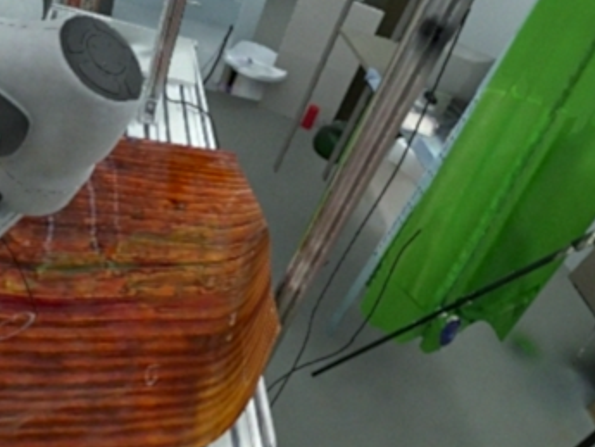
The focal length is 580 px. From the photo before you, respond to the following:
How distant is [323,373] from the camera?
179.3 centimetres

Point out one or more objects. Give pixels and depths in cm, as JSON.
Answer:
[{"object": "glasses", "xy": [16, 323], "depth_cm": 63.0}]

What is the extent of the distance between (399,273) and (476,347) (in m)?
0.784

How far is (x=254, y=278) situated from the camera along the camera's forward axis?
0.805 meters

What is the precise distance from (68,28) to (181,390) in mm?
436

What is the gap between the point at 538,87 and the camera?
1.282 metres

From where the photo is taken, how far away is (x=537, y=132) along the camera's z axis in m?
1.364

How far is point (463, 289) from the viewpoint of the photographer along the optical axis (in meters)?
1.556

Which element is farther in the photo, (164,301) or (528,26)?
(528,26)

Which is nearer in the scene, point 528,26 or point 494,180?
point 528,26

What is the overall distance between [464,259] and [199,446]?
1.100m

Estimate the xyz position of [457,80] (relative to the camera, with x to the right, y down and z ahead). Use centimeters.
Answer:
(45.1, -40.5, 166.3)

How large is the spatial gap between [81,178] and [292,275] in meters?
0.304

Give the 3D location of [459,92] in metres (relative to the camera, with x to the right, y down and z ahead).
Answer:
(0.463, -0.377, 1.692)

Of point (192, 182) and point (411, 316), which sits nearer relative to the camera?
point (192, 182)

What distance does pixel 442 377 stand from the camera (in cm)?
198.3

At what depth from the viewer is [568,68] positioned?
4.171ft

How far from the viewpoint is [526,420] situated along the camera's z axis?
198.5cm
